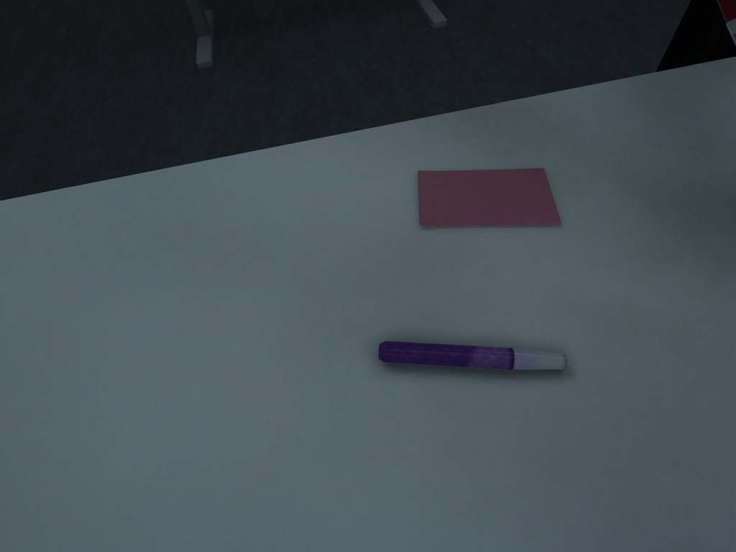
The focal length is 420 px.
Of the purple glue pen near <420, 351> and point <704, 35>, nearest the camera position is the purple glue pen near <420, 351>.
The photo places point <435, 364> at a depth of 29 centimeters.
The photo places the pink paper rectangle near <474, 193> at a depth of 40 centimeters.
